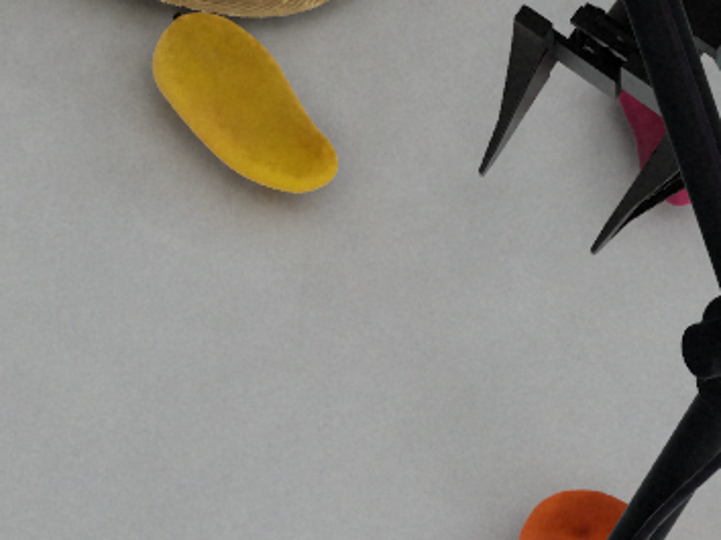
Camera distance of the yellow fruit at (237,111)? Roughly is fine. Approx. 2.9 metres.
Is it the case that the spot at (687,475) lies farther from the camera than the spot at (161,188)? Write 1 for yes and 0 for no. 0
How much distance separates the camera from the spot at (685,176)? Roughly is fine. Approx. 2.2 metres.
